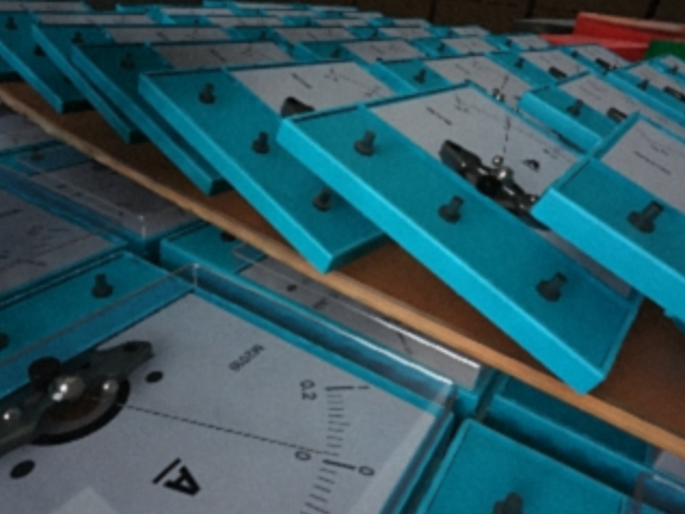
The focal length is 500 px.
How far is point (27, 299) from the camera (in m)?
0.135
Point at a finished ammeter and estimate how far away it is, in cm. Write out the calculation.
Location: (418, 167)
Opposite edges: (371, 99), (634, 319)
Size in the image = sqrt((634 - 371)**2 + (319 - 99)**2) = 343 px
Actual size ~ 9.6 cm
Distance from the camera = focal length * actual size / size in the image = 500 * 9.6 / 343 = 14.0 cm
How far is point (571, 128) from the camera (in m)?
0.192
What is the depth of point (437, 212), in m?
0.123
